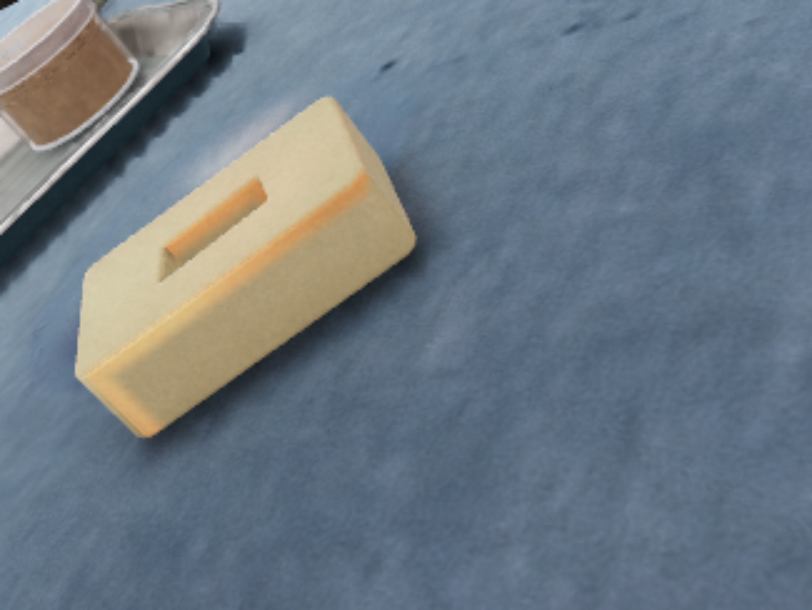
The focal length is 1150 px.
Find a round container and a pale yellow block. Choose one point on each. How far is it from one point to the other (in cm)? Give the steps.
Round container: at (73, 53), depth ≈ 60.4 cm
Pale yellow block: at (303, 243), depth ≈ 32.3 cm
Offset in the image plane ≈ 15.8 cm
Depth offset = 60.4 - 32.3 = 28.1 cm
Total distance = sqrt(offset in the image plane^2 + depth offset^2) = sqrt(15.8^2 + 28.1^2) = 32.2 cm
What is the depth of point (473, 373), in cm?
27.4
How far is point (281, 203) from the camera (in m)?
0.33
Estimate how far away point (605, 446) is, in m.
0.23
